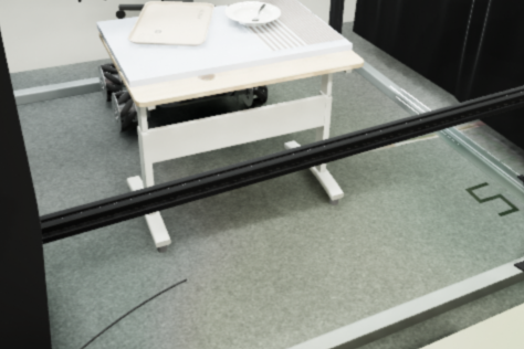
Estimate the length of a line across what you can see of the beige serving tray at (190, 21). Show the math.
Actual span ≈ 26.9 cm
Edges: (136, 22), (209, 25)
Span in the image = sqrt((209 - 136)^2 + (25 - 22)^2) = 73 px
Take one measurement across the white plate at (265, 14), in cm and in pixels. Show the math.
Actual span ≈ 20.5 cm
Edges: (225, 13), (280, 13)
Span in the image = 280 - 225 = 55 px
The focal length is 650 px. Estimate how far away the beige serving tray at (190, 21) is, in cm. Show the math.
Depth = focal length * actual span / span in the image = 650 * 26.9 / 73 = 239.5 cm
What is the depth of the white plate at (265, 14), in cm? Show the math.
Depth = focal length * actual span / span in the image = 650 * 20.5 / 55 = 242.3 cm
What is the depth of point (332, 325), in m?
2.087
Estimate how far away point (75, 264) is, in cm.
226.8
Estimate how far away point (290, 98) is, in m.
3.326
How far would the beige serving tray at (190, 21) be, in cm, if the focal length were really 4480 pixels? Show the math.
Depth = focal length * actual span / span in the image = 4480 * 26.9 / 73 = 1650.8 cm
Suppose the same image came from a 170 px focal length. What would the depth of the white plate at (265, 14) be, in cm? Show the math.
Depth = focal length * actual span / span in the image = 170 * 20.5 / 55 = 63.4 cm
